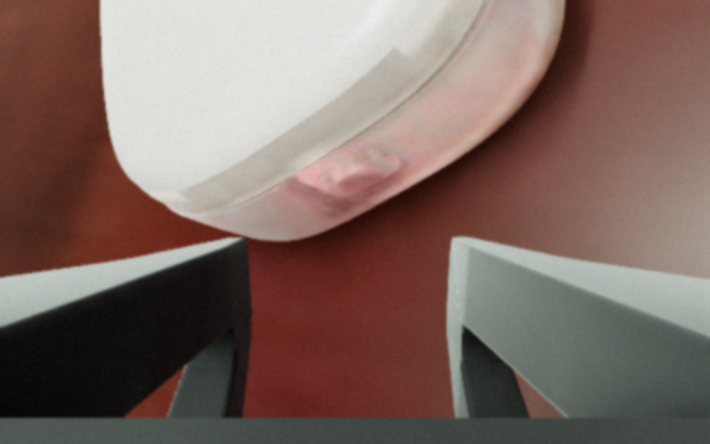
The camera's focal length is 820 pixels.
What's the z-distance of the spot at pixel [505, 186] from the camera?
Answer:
Approximately 18.1 centimetres
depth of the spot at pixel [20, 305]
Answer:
Approximately 4.8 centimetres
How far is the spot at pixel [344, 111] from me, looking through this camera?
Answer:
Approximately 16.2 centimetres
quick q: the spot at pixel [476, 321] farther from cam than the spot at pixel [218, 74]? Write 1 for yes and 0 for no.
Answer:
0
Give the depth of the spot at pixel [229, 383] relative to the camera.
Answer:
Approximately 9.8 centimetres
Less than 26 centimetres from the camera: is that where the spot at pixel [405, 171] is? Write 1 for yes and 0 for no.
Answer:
1
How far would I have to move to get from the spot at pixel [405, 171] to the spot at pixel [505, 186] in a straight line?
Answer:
Approximately 2.2 centimetres
